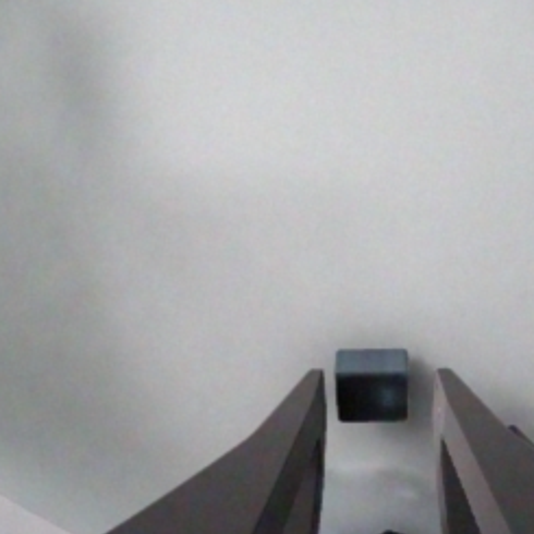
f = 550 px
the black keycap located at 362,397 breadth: 0.016 m
